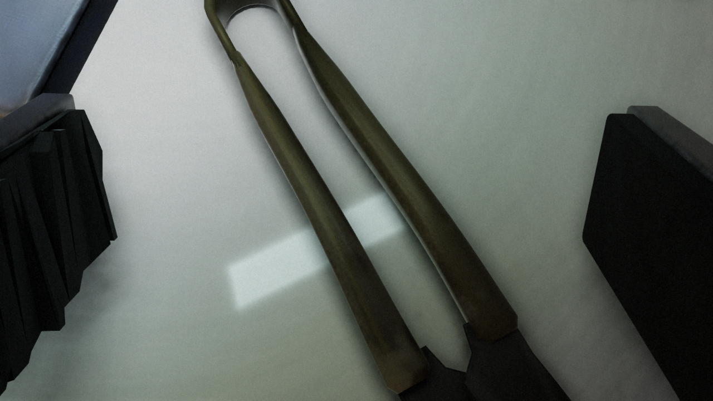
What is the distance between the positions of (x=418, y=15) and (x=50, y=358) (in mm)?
83

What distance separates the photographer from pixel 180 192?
0.10m

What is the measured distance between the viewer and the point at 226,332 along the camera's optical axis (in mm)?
98

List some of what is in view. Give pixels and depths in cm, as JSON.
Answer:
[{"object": "thread snips", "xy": [489, 333], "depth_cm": 9.0}]

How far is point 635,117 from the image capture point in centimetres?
8.0

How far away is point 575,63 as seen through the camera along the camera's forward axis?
113 millimetres

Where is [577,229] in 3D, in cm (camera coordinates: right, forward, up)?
(3.6, 10.4, -0.5)

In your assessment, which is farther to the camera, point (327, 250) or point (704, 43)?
point (704, 43)

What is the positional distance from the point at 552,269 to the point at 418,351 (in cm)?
2.7

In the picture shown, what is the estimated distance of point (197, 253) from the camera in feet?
0.33

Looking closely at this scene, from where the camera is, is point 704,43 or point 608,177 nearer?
point 608,177

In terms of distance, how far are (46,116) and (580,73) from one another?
8.5cm

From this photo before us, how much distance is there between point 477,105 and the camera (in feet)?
0.36

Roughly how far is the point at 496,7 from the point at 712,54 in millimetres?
39

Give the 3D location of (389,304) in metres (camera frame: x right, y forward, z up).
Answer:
(0.005, 0.091, -0.015)

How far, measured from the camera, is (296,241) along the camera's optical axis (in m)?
0.10

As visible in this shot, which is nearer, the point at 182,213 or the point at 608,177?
the point at 608,177

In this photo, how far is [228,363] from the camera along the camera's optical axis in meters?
0.10
